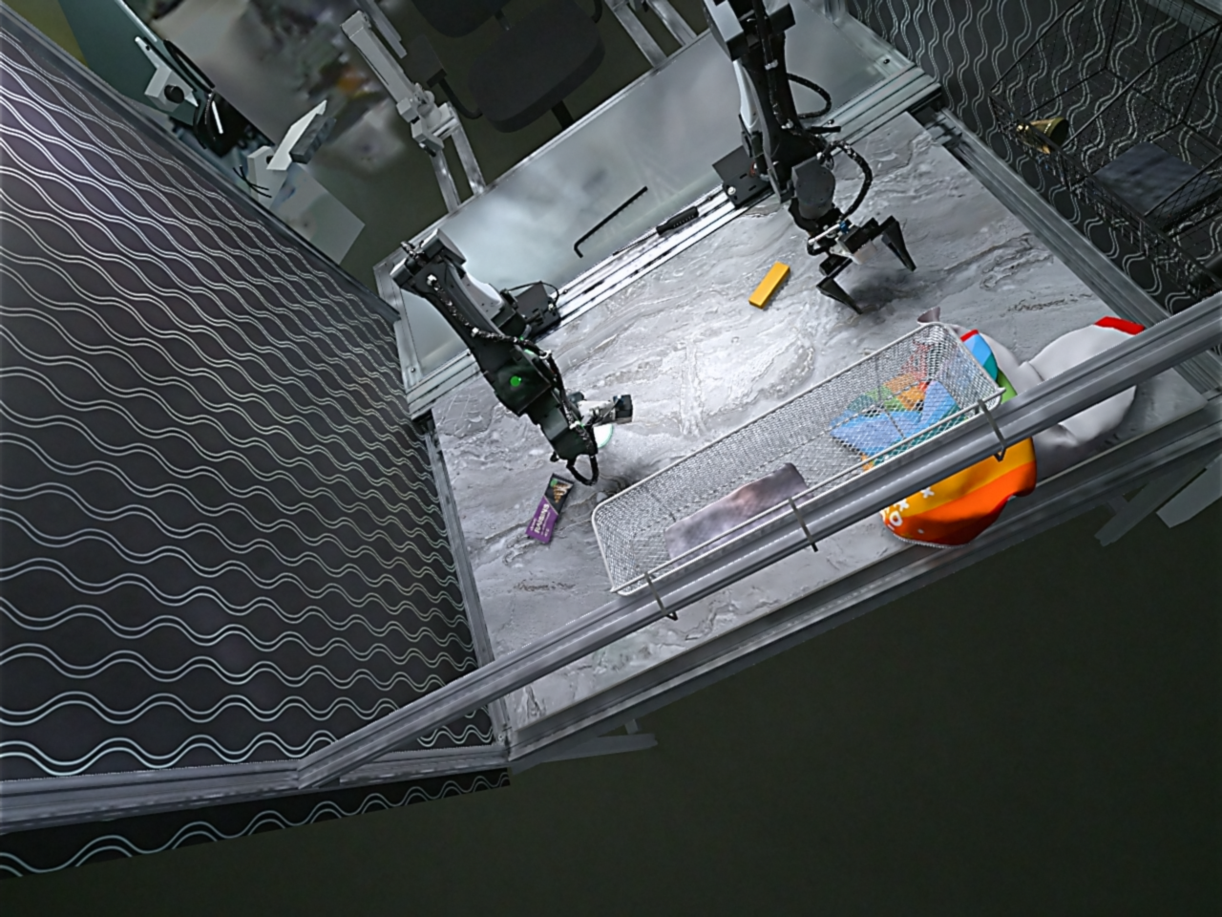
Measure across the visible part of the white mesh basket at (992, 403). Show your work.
Actual size ≈ 40.8 cm
Opposite edges: (606, 568), (992, 378)
Apparent size = √((992 - 606)² + (568 - 378)²) = 430 px
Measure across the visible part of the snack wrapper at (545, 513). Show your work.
Actual size ≈ 12.4 cm
Opposite edges: (535, 538), (563, 476)
Apparent size = √((563 - 535)² + (538 - 476)²) = 68 px
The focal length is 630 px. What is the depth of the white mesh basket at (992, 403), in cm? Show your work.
Depth = focal length × actual size / apparent size = 630 × 40.8 / 430 = 59.8 cm
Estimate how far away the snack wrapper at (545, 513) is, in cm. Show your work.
Depth = focal length × actual size / apparent size = 630 × 12.4 / 68 = 114.9 cm
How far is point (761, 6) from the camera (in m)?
0.827
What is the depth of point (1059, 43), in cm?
82.0
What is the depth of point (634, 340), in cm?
121.9
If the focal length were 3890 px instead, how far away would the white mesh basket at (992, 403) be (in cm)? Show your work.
Depth = focal length × actual size / apparent size = 3890 × 40.8 / 430 = 369.1 cm
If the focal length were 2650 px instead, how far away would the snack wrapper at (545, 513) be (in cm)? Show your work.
Depth = focal length × actual size / apparent size = 2650 × 12.4 / 68 = 483.2 cm
